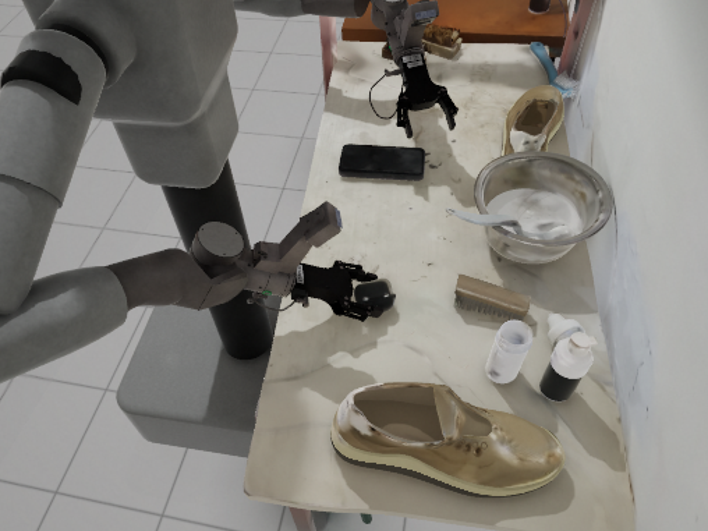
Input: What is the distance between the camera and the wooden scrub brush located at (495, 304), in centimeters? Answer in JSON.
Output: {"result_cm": 89.2}
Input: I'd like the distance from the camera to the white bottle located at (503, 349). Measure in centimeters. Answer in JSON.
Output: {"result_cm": 77.8}
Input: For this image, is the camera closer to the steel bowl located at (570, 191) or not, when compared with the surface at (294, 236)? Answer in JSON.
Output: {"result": false}
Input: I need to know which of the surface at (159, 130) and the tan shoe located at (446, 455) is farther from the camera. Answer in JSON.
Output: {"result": "surface at (159, 130)"}
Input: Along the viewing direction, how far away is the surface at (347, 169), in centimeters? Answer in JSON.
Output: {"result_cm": 111.3}
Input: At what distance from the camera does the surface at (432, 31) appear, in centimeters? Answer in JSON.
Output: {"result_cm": 136.6}
